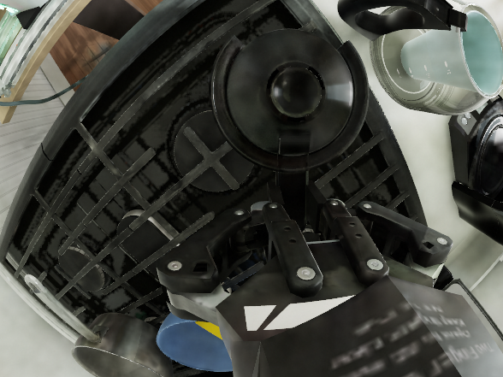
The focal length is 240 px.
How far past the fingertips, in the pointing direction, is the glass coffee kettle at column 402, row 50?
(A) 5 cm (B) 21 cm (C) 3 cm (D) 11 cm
A

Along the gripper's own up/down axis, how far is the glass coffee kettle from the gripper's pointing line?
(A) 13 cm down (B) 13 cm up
B

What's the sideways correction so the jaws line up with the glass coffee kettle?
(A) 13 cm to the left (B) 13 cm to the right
B

